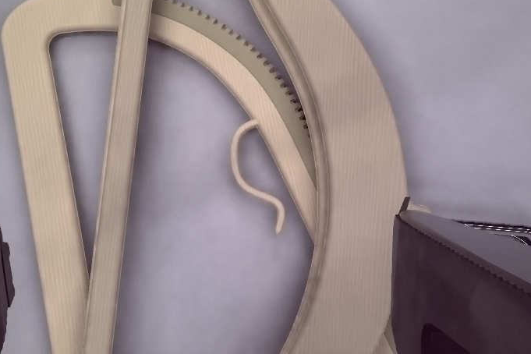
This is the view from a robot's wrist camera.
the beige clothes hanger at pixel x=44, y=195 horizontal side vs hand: Left
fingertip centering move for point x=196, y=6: Left by 0.009 m, then up by 0.019 m
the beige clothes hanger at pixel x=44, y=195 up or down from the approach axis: Down
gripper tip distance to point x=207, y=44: 0.086 m
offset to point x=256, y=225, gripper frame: Right by 0.007 m, then down by 0.033 m, then forward by 0.068 m
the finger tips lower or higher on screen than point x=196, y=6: Lower
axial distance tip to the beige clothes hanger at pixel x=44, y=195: 0.064 m
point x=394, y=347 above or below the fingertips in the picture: Below
